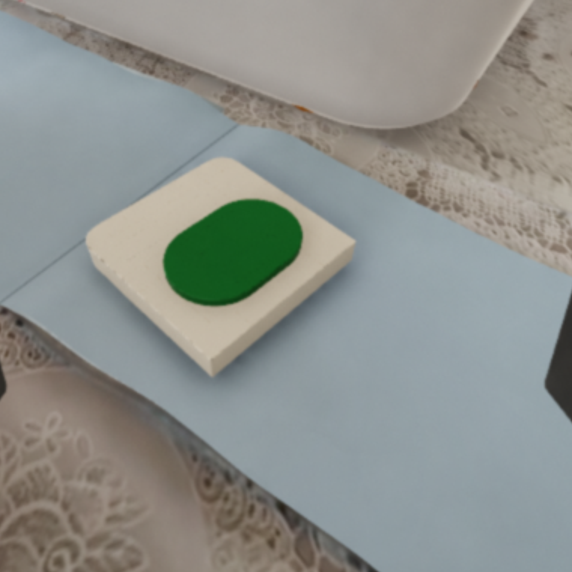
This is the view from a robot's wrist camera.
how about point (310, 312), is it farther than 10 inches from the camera No
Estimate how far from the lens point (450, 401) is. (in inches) 5.9 inches
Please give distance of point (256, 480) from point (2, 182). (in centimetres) 14.9 centimetres
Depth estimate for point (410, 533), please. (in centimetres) 12.6 centimetres
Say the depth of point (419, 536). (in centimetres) 12.5 centimetres
